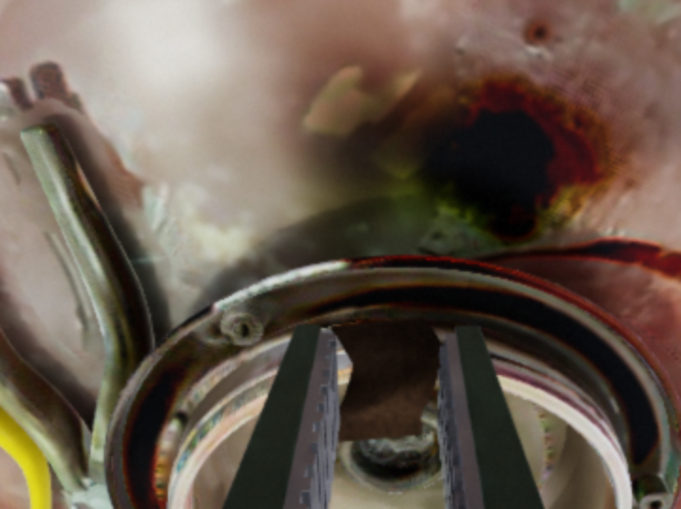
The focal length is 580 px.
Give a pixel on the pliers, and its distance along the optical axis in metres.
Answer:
(12, 372), 0.207 metres

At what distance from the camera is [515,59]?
0.152 metres

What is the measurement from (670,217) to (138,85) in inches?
6.45

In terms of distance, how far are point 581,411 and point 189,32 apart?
0.489ft

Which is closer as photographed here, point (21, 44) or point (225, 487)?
point (21, 44)

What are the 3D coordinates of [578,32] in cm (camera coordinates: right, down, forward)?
(6.4, -5.9, 14.7)

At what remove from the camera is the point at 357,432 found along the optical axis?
0.123 meters

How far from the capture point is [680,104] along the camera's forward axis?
155mm

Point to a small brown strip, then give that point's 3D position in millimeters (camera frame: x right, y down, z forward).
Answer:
(391, 406), at (10, 30, 118)

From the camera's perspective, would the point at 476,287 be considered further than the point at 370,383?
Yes

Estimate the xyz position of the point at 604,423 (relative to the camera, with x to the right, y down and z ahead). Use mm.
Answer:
(78, 50, 170)

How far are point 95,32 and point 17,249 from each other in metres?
0.078

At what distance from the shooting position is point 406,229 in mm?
182

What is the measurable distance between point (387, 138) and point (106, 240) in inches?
3.48

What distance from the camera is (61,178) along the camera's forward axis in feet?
0.551

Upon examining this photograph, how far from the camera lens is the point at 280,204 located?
0.181m

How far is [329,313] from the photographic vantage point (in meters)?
0.170

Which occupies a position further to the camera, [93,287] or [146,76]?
[93,287]

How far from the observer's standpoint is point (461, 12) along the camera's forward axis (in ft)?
0.481
